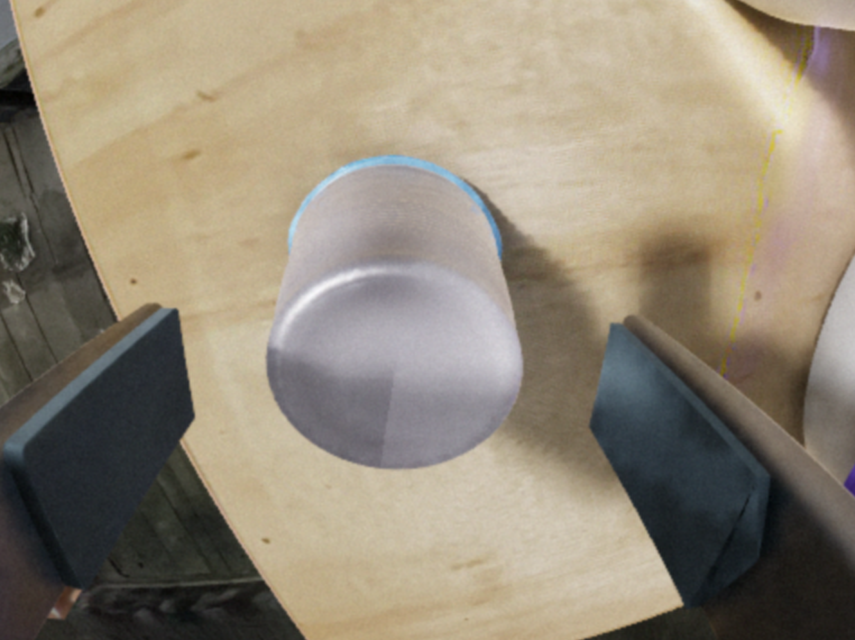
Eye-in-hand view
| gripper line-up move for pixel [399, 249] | right 0.0 in and up 0.7 in |
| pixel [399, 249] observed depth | 3.2 in |
